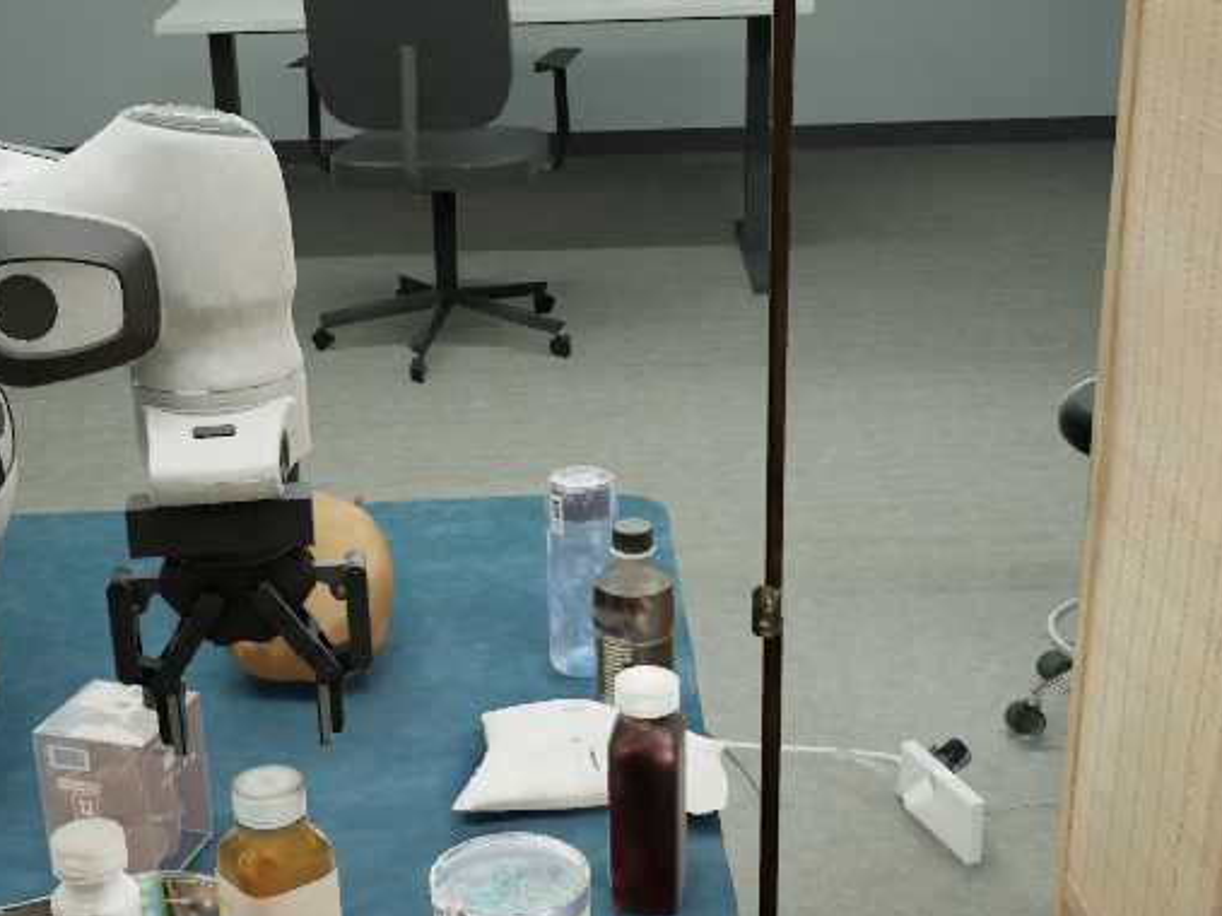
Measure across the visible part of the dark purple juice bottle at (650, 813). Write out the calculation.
Real size: about 5.2 cm
Opposite edges: (607, 813), (686, 813)
Apparent size = 686 - 607 = 79 px
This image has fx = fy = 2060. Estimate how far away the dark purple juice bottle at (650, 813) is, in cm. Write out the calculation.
Depth = focal length * real size / apparent size = 2060 * 5.2 / 79 = 135.6 cm
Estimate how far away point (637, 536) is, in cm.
150.0
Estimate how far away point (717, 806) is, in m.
1.424
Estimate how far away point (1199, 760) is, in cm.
212.8
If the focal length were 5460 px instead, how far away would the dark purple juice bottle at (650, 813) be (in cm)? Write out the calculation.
Depth = focal length * real size / apparent size = 5460 * 5.2 / 79 = 359.4 cm
